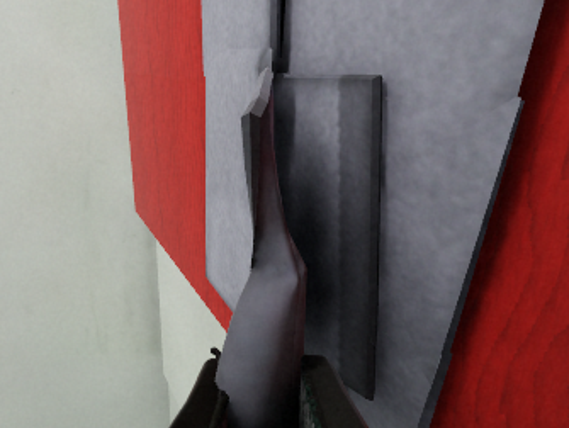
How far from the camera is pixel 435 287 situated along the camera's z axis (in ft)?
0.348

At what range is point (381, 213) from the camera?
0.117 meters

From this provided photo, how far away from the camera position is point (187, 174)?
27.7 cm

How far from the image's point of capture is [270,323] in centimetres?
6.8

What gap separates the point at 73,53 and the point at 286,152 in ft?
1.726

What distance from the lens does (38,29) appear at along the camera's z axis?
1.623 ft

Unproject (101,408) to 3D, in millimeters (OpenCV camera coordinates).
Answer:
(-371, 386, 792)

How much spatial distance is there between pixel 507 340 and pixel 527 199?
37 mm

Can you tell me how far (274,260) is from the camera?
0.249 feet

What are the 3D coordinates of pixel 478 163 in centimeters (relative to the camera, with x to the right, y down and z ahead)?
(4.4, -1.2, 9.0)

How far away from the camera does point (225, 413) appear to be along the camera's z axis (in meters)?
0.064

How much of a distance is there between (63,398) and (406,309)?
32.58 inches

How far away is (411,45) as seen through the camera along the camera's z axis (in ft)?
0.320

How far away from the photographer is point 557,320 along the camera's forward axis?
3.58 inches

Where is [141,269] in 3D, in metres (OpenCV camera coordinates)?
(-0.266, 0.098, 0.721)
